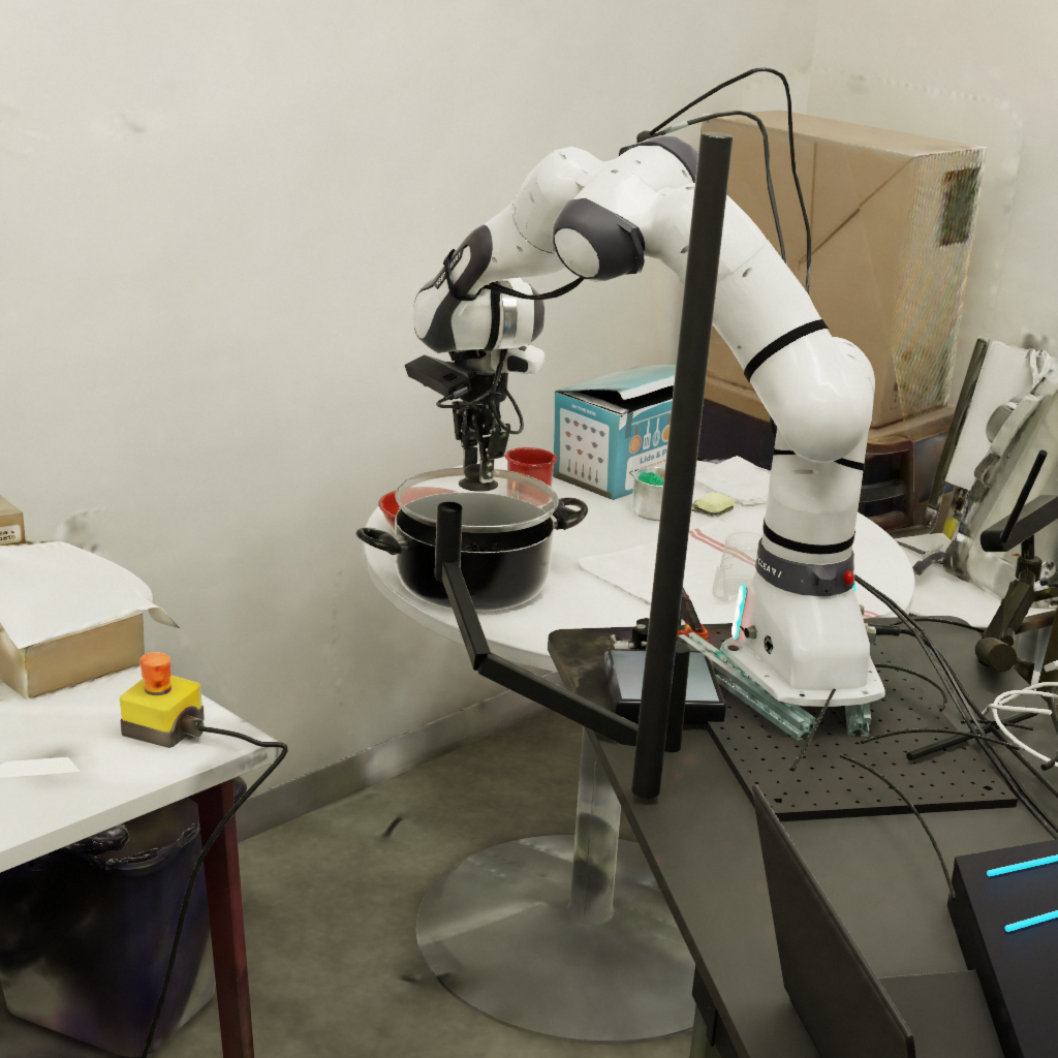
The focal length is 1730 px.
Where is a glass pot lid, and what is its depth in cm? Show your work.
Location: (507, 501)
Edges: (395, 498), (558, 498)
Size in pixels = 558 - 395 = 163 px
Physical size ≈ 24.7 cm
Depth = focal length * physical size / size in pixels = 1730 * 24.7 / 163 = 262.2 cm
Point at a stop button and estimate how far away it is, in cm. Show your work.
Location: (160, 704)
Edges: (162, 652), (162, 745)
Size in pixels = 745 - 652 = 93 px
Physical size ≈ 11.6 cm
Depth = focal length * physical size / size in pixels = 1730 * 11.6 / 93 = 215.8 cm
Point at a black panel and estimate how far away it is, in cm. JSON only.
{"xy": [822, 957], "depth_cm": 141.1}
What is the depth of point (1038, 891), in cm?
171.9
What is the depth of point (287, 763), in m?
3.38
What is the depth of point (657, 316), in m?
3.77
